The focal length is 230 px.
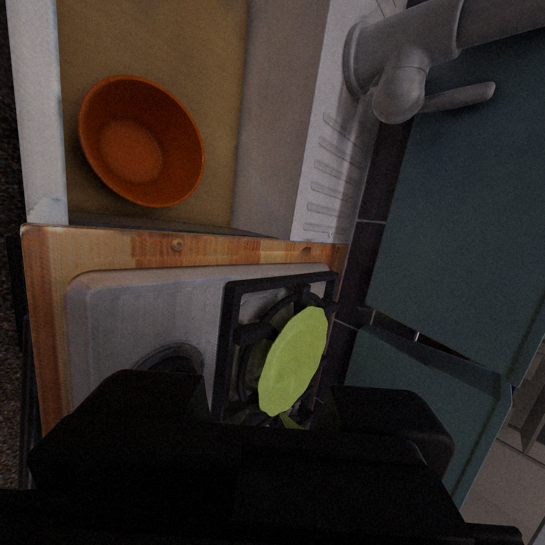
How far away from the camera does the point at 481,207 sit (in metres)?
0.168

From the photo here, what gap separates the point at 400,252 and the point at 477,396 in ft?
0.410

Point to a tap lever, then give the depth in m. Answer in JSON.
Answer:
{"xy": [400, 98], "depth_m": 0.169}

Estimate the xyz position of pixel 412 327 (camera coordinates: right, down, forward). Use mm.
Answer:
(127, 50, 207)

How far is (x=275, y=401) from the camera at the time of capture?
18.6 cm

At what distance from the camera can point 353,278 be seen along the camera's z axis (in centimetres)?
28.2

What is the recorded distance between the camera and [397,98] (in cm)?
17.0

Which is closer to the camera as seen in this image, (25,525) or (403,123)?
(25,525)

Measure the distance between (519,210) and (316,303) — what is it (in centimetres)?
15.7

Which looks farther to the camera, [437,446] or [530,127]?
[530,127]

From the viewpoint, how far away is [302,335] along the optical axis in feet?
0.649

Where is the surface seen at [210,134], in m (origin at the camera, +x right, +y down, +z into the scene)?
(-0.060, -0.134, 0.221)

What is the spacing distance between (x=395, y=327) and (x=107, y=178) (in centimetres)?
29.7

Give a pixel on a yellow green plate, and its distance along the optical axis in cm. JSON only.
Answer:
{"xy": [303, 340], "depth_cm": 20.3}

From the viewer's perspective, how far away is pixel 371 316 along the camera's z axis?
0.888 ft

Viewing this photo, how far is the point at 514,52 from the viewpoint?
0.154 meters

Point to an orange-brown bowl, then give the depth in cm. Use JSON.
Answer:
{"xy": [125, 151], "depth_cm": 17.5}

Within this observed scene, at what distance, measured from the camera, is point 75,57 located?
0.147 m

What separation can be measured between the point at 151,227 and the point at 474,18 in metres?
0.235

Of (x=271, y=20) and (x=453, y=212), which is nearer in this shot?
(x=453, y=212)
